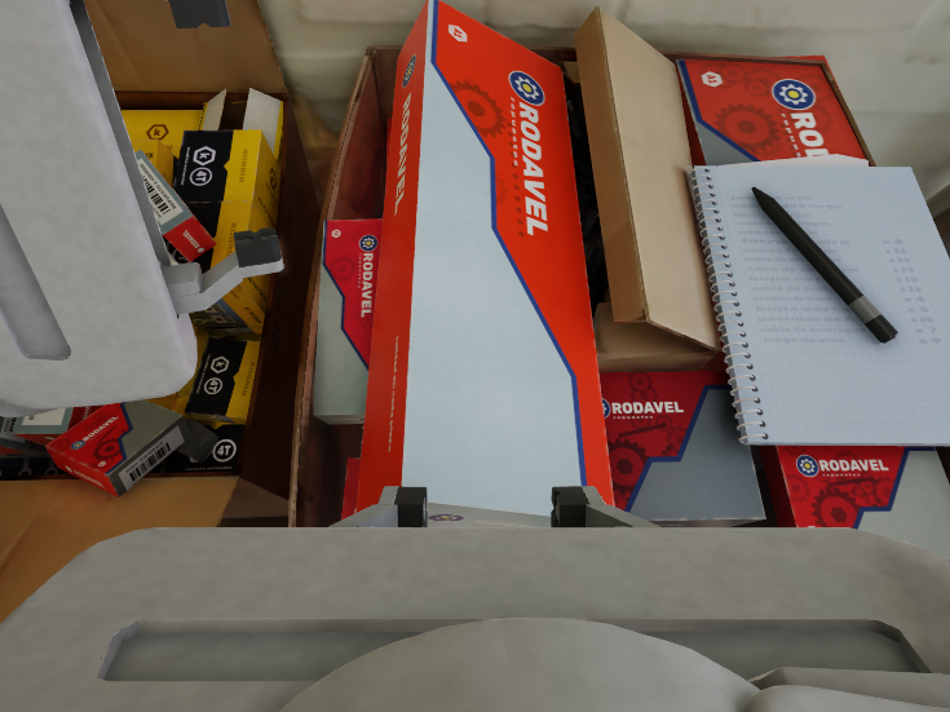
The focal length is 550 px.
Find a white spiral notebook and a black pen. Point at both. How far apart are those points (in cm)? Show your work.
White spiral notebook: at (796, 368), depth: about 34.4 cm
Black pen: at (783, 222), depth: about 37.8 cm
Offset across the image: about 9.8 cm
Depth offset = 37.8 - 34.4 = 3.4 cm
Straight-line distance = sqrt(offset across the image^2 + depth offset^2) = sqrt(9.8^2 + 3.4^2) = 10.4 cm
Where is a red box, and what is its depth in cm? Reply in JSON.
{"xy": [745, 131], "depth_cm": 43.2}
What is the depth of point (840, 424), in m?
0.33
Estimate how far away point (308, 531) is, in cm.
13.8
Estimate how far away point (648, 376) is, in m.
0.37
